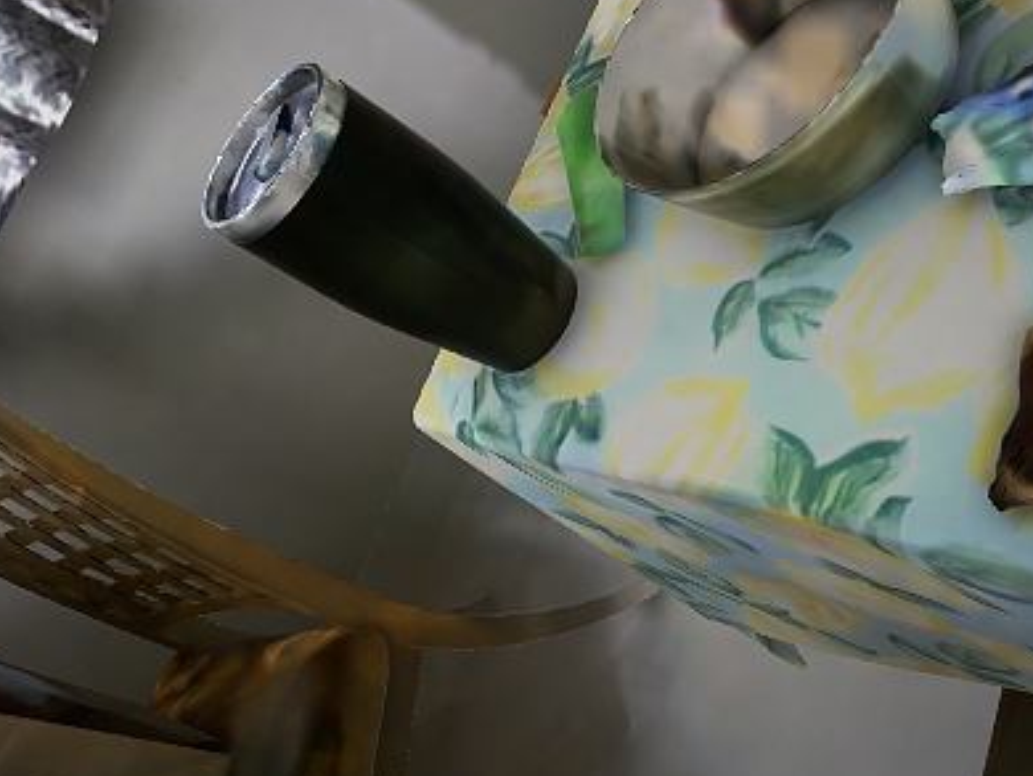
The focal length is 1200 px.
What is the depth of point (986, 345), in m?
0.404
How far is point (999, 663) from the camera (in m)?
0.554
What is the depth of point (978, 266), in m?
0.422
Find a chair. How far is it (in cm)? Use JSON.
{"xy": [343, 732], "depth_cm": 109.6}
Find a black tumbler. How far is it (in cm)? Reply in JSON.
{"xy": [425, 263], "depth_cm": 53.3}
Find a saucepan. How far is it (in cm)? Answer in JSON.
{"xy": [692, 91], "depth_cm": 58.5}
